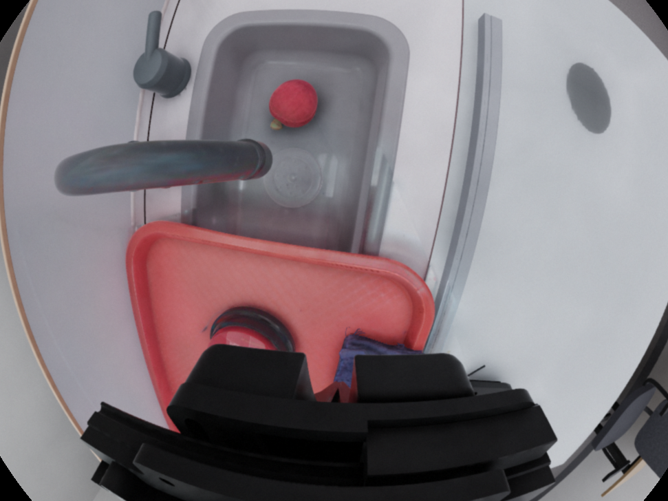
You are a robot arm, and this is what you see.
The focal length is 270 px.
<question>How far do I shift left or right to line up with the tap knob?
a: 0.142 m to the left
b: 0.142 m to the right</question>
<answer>a</answer>
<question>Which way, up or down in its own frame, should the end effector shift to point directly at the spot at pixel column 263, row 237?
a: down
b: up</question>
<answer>b</answer>
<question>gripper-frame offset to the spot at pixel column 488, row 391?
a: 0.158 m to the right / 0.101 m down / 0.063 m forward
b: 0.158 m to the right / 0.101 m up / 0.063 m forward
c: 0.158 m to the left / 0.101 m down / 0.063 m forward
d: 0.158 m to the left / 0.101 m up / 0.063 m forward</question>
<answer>a</answer>
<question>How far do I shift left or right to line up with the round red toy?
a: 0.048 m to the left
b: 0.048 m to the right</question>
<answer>a</answer>
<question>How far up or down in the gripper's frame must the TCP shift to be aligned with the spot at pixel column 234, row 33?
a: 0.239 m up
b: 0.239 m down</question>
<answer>a</answer>
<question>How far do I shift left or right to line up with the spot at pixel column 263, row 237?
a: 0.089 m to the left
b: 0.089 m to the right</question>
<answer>a</answer>
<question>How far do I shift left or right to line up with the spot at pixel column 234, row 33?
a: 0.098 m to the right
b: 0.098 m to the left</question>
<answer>b</answer>
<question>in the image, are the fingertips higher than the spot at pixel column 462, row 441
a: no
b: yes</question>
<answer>b</answer>
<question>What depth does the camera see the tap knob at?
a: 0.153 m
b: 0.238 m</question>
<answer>a</answer>
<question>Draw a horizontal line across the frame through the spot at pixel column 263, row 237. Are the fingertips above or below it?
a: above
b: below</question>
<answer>b</answer>
